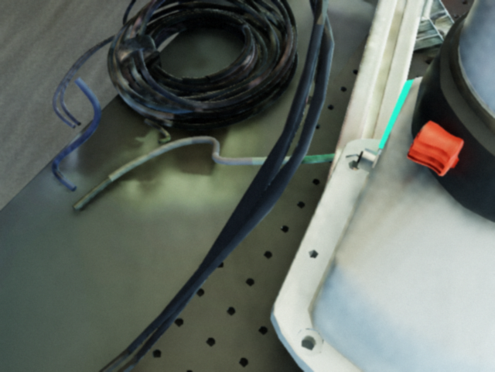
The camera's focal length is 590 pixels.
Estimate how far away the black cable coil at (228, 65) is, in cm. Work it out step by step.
True span ≈ 16.7 cm
Edges: (107, 65), (297, 65)
Apparent span = 297 − 107 = 190 px
Distance = focal length × true span ÷ apparent span = 590 × 16.7 ÷ 190 = 51.9 cm
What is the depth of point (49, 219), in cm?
45.3
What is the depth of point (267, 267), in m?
0.43
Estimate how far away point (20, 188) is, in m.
1.32
